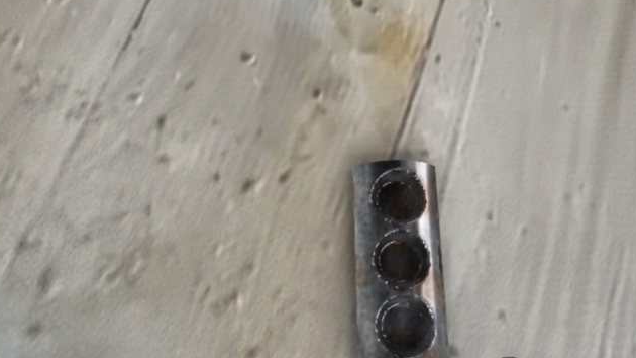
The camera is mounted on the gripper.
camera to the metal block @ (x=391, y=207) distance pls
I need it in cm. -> It's about 18.3cm away.
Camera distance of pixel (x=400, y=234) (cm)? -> Depth: 17.6cm.
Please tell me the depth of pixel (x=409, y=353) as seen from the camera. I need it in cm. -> It's 16.4cm away.
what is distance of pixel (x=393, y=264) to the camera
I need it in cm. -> Roughly 17.7cm from the viewpoint.
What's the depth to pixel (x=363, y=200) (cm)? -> Maybe 18.1cm.
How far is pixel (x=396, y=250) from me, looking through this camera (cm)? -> Around 17.9cm.
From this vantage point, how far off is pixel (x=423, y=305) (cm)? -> About 16.8cm.
